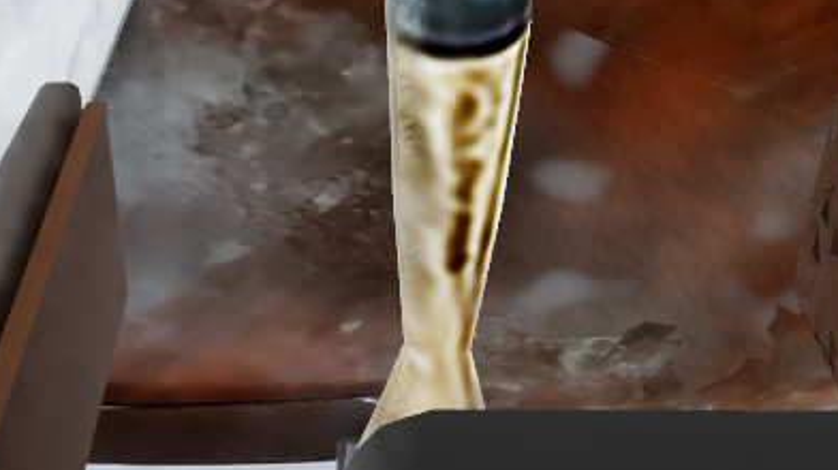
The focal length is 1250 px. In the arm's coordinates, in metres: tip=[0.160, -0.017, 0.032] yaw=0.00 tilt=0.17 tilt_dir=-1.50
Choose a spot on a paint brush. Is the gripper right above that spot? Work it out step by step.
Paint brush: pixel (460, 146)
Where the gripper would land: (447, 59)
Offset right in the image ≈ 0.002 m
Offset up in the image ≈ -0.012 m
Image right, in the arm's axes = (cos(yaw), sin(yaw)) = (cos(0.00), sin(0.00)) = (1.000, 0.000)
Image up, in the arm's axes = (-sin(yaw), cos(yaw)) = (0.000, 1.000)
Move = offset right * image right + offset up * image up = 0.002 * (1.000, 0.000) + (-0.012) * (0.000, 1.000) = (0.002, -0.012) m
Goal = tip + move = (0.160, -0.017) + (0.002, -0.012) = (0.162, -0.029) m
Distance to move = sqrt(0.002^2 + (-0.012)^2) = 0.012 m
Lined up (within 0.02 m)? 0.012 < 0.02, so yes
